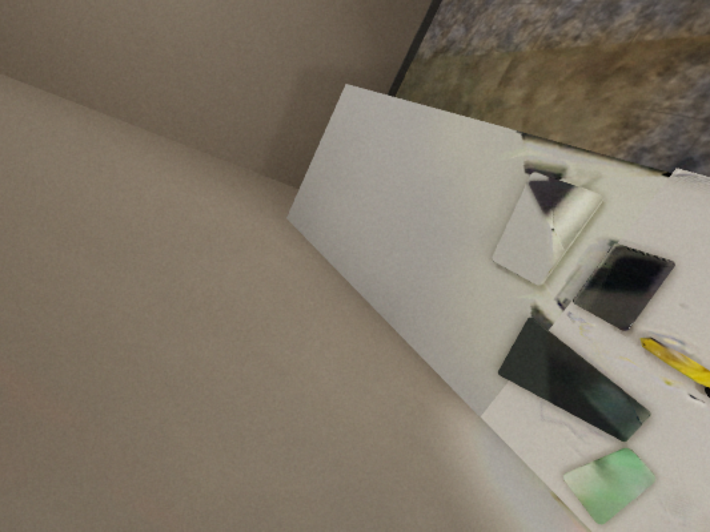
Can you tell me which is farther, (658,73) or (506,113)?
(506,113)

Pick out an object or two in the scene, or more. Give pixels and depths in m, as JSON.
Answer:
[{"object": "dark grey slab", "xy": [585, 394], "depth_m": 0.474}, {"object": "black phone", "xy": [613, 287], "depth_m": 0.460}, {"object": "light green rectangle", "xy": [604, 491], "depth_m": 0.441}, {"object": "white rounded slab", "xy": [542, 216], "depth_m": 0.561}]

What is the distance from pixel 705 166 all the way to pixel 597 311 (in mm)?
1123

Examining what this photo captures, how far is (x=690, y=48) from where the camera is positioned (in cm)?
95.5

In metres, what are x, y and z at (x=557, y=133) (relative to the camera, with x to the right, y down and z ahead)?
(1.137, -0.677, 1.296)

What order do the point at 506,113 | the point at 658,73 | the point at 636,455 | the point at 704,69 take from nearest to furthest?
the point at 636,455
the point at 704,69
the point at 658,73
the point at 506,113

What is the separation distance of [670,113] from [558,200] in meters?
1.14

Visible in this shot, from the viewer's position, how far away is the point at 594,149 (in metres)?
1.17

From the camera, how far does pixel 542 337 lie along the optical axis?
1.768 ft

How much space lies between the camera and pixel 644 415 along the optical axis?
0.41m

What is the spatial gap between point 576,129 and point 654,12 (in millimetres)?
543

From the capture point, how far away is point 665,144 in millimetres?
983

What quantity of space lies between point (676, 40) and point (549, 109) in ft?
1.61

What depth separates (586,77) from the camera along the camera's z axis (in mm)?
1226

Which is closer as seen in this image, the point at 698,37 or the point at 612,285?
the point at 612,285

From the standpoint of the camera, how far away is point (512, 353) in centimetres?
58.1

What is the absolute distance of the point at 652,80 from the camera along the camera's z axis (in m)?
1.04

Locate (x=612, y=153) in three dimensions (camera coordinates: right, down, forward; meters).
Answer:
(1.262, -0.514, 1.116)
